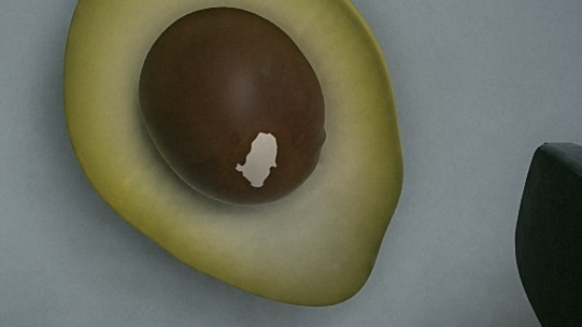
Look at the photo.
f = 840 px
camera-nearest of the spot at 469,11 and the halved avocado located at 206,122 - The halved avocado located at 206,122
camera range to the spot at 329,12 - 157 millimeters
the spot at 137,318 camera range - 228 millimeters
sensor-to-spot at 550,193 distance - 125 millimeters
range to the spot at 402,115 - 204 millimeters
the spot at 13,65 camera range - 197 millimeters
Distance (the spot at 402,115, the halved avocado located at 206,122) - 70 millimeters
